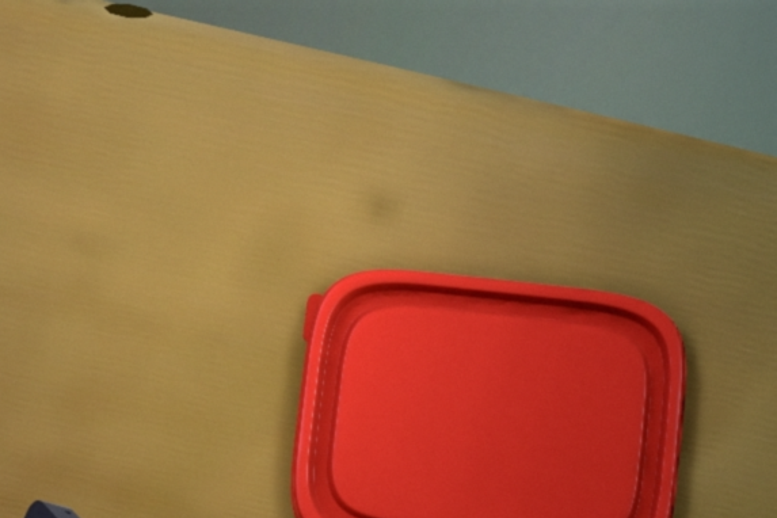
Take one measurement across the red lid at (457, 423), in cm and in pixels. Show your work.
Actual span ≈ 15.3 cm
Opposite edges: (298, 407), (680, 447)
Span in the image = √((680 - 298)² + (447 - 407)²) = 384 px
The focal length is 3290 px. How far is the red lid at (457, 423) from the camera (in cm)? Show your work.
Depth = focal length × actual span / span in the image = 3290 × 15.3 / 384 = 131.1 cm
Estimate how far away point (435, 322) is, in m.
1.32
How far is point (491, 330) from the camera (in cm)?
132.3
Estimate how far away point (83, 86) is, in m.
1.36
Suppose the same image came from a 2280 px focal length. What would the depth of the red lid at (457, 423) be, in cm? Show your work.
Depth = focal length × actual span / span in the image = 2280 × 15.3 / 384 = 90.8 cm
